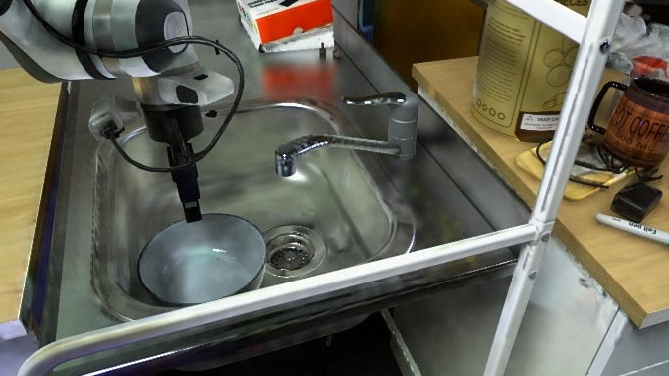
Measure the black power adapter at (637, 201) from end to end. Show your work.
Actual size ≈ 5.4 cm
Edges: (618, 192), (653, 209)
Size in the image = √((653 − 618)² + (209 − 192)²) = 39 px
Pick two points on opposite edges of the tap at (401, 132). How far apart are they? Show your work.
Actual size ≈ 10.8 cm
Edges: (399, 160), (405, 89)
Size in the image = √((405 − 399)² + (160 − 89)²) = 71 px
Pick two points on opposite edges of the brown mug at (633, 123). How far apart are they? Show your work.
Actual size ≈ 13.3 cm
Edges: (616, 158), (657, 78)
Size in the image = √((657 − 616)² + (158 − 78)²) = 90 px
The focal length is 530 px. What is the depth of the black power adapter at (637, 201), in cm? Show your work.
Depth = focal length × actual size ÷ size in the image = 530 × 5.4 ÷ 39 = 73.4 cm
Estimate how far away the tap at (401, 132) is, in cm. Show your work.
Depth = focal length × actual size ÷ size in the image = 530 × 10.8 ÷ 71 = 80.6 cm
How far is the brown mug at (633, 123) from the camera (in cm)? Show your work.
Depth = focal length × actual size ÷ size in the image = 530 × 13.3 ÷ 90 = 78.3 cm
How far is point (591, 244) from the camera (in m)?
0.67
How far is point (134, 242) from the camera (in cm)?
80.7
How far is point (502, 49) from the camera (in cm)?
79.9
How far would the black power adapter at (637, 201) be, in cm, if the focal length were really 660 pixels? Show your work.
Depth = focal length × actual size ÷ size in the image = 660 × 5.4 ÷ 39 = 91.4 cm
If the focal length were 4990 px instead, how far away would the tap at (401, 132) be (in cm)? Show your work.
Depth = focal length × actual size ÷ size in the image = 4990 × 10.8 ÷ 71 = 759.0 cm
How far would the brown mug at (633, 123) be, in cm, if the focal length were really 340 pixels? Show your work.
Depth = focal length × actual size ÷ size in the image = 340 × 13.3 ÷ 90 = 50.2 cm
